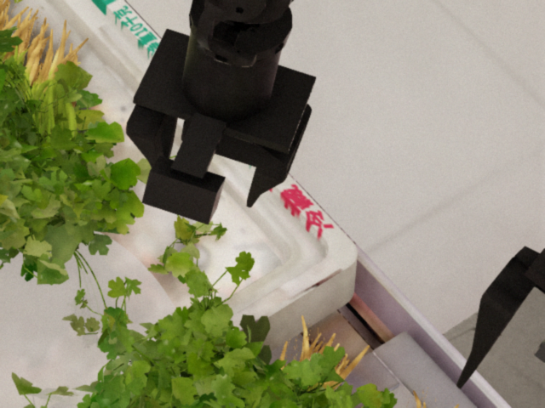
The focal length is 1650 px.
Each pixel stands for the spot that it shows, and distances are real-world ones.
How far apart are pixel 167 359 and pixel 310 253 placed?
0.584 ft

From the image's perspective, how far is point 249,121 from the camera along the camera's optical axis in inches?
40.42

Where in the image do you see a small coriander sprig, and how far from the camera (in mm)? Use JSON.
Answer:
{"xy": [181, 262], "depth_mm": 1188}

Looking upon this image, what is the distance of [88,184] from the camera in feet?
3.734

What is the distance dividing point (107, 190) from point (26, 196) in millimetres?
56

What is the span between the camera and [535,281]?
92.0 cm

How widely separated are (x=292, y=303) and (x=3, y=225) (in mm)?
211

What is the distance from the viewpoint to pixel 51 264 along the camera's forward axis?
1.127 meters

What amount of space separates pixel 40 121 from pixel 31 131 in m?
0.036

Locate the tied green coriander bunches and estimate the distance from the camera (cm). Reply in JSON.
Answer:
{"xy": [306, 355], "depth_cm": 112.6}

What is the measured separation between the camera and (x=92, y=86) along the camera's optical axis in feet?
4.306

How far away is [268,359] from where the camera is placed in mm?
1101

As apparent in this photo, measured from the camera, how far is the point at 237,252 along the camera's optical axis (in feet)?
3.994

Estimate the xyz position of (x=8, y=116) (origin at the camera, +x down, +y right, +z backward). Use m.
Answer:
(-0.064, -0.191, -1.186)

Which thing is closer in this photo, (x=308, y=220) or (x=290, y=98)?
(x=290, y=98)

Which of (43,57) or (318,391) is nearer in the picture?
(318,391)

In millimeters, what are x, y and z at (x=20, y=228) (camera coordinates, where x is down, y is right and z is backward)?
(17, -174, -1138)

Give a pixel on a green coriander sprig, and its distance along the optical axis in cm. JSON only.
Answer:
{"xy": [91, 322], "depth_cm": 115.0}

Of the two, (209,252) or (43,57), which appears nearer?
(209,252)

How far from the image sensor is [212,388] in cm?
99.4
